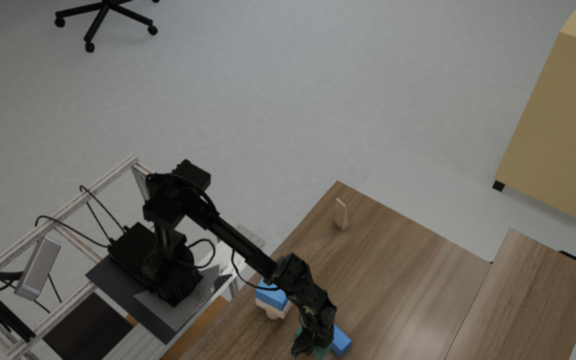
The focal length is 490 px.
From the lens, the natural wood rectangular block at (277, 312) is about 93 cm away.
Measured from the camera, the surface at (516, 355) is 78 cm away.
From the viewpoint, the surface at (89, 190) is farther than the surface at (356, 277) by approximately 19 cm.
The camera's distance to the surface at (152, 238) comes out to 104 cm.
